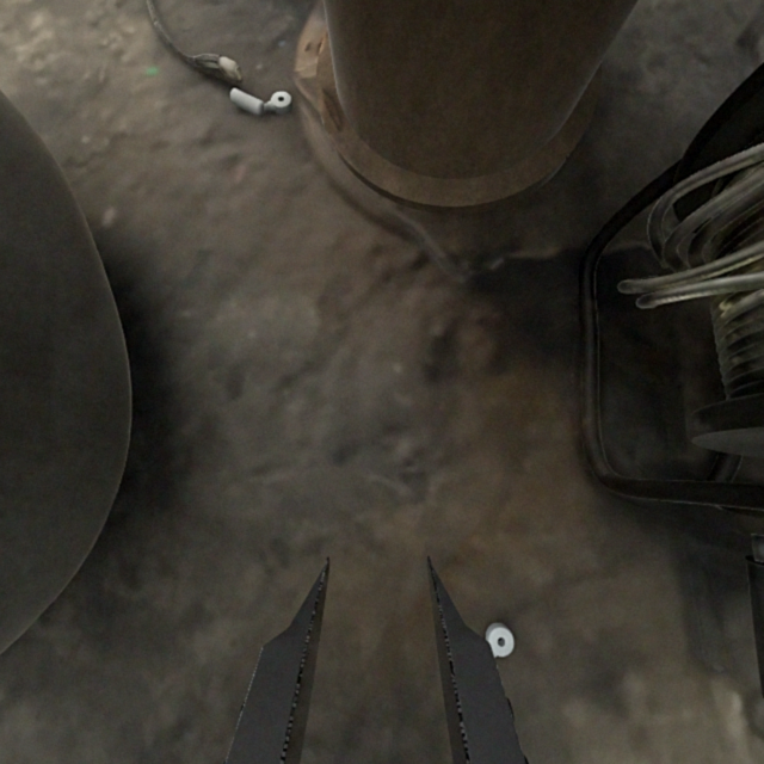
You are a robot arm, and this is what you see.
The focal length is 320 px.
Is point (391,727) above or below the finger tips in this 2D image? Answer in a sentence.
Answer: Point (391,727) appears below the finger tips in the 2D image.
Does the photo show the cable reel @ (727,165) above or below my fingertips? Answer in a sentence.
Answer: In the photo, the cable reel @ (727,165) is above the fingertips.
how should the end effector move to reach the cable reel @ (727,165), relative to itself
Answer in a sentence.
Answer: Along the gripper's own axes, the cable reel is offset from the fingertips by 21.8 cm to the right, 16.7 cm up and 14.1 cm forward.
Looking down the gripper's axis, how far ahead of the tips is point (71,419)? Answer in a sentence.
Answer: Counting only the direction the gripper points, point (71,419) is ahead of the jaw tips by 8.2 cm.
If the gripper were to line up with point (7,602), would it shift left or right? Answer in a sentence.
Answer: The lateral correction needed for point (7,602) is to the left.
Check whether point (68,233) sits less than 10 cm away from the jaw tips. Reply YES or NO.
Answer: NO
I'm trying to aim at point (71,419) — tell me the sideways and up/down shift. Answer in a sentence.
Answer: Centering the claw on point (71,419) means moving it 18.6 cm to the left and 2.0 cm up.
